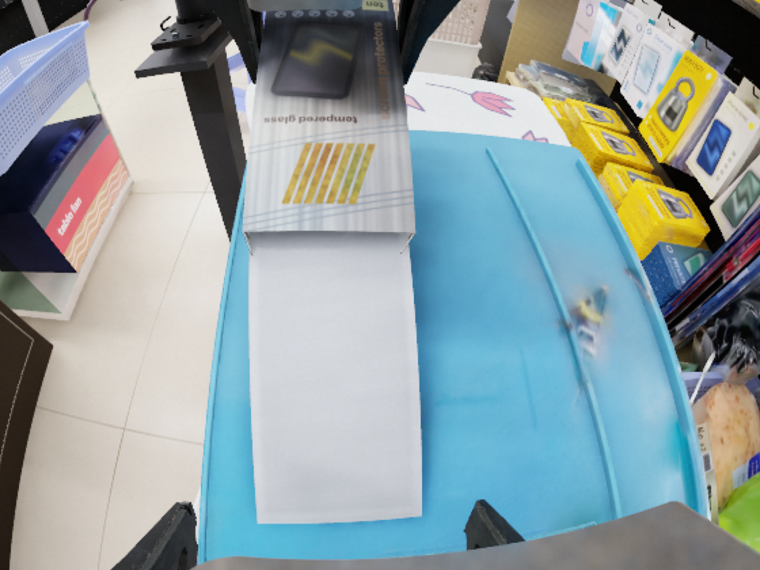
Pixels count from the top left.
Query: Which way, up or down in the wrist camera picture, should the jaws move so they point straight at the white patterned table at (491, 113)? Reply in plain English.
Result: It has to go up to point at the white patterned table at (491, 113).
Query: Tell me the sideways distance I'd have to cover to line up with the pale rectangular sheet at (353, 463). Roughly is fine. Reply in plain English.
Result: Roughly 1cm right.
Query: What lateral correction lines the TCP up with the white patterned table at (491, 113)? Roughly is fine. Reply in plain English.
Result: About 16cm right.
